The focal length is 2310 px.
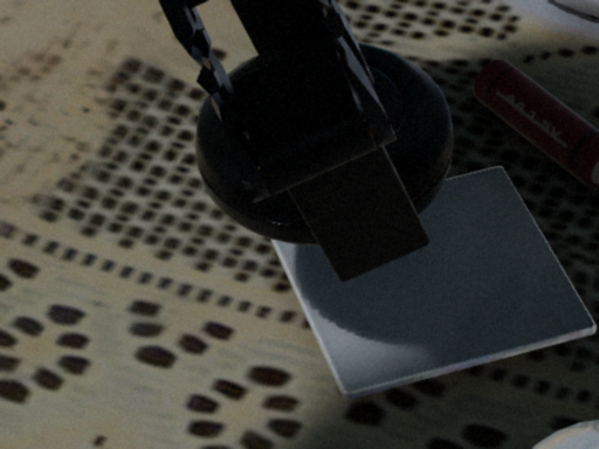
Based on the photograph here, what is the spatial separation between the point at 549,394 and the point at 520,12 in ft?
0.513

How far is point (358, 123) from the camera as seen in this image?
0.480 meters

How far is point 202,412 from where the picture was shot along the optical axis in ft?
1.915

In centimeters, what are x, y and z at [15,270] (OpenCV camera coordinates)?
(-7.7, 1.2, 62.4)

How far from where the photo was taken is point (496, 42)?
2.254ft

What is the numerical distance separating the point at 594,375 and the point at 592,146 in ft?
0.237

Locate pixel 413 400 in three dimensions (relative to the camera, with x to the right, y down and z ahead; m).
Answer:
(0.029, 0.044, 0.583)

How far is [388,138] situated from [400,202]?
0.050 metres

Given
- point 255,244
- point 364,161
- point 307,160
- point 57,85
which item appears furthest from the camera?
point 57,85

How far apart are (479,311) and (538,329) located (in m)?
0.016

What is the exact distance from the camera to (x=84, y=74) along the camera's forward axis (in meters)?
0.682

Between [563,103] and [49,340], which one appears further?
[563,103]

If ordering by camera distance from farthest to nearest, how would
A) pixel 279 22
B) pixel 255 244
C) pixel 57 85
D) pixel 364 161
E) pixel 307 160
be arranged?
pixel 57 85, pixel 255 244, pixel 279 22, pixel 364 161, pixel 307 160

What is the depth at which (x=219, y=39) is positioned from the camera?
69.0 centimetres

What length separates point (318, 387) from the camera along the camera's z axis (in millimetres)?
588

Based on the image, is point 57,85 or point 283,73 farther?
point 57,85

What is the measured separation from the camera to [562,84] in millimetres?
672

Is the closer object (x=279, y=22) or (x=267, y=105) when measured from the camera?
(x=267, y=105)

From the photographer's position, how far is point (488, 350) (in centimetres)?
58.9

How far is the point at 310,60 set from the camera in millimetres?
497

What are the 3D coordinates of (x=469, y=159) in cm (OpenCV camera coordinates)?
(4.8, -1.8, 64.9)

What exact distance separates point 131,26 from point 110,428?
15.7 cm

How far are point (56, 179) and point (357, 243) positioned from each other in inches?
5.58
